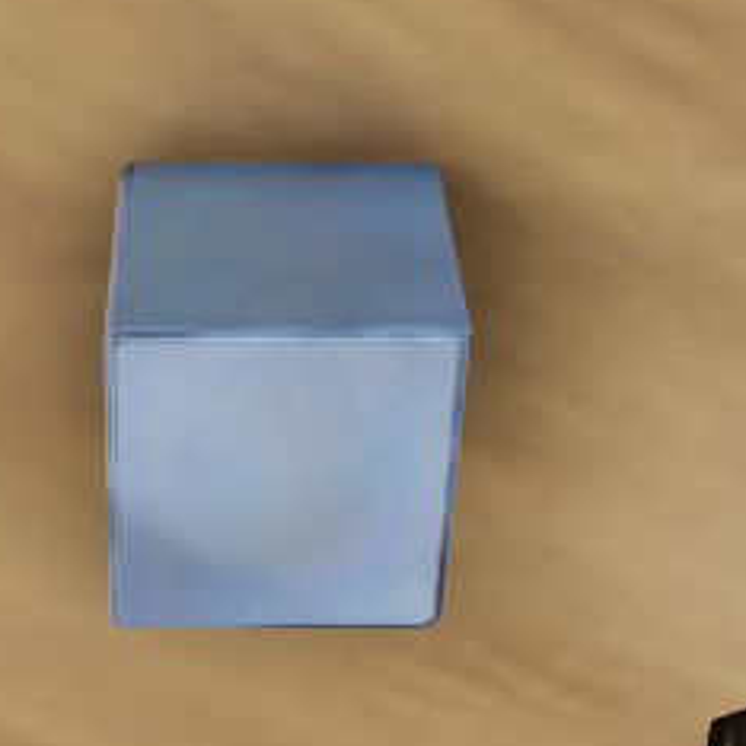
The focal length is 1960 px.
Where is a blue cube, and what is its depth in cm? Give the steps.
Location: (224, 470)
Edge pixels: (288, 160), (288, 627)
Size in pixels = 627 - 160 = 467 px
True size ≈ 4.0 cm
Depth = focal length * true size / size in pixels = 1960 * 4.0 / 467 = 16.8 cm
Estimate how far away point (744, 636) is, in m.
0.203
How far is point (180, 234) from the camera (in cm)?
16.1
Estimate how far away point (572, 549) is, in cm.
19.7
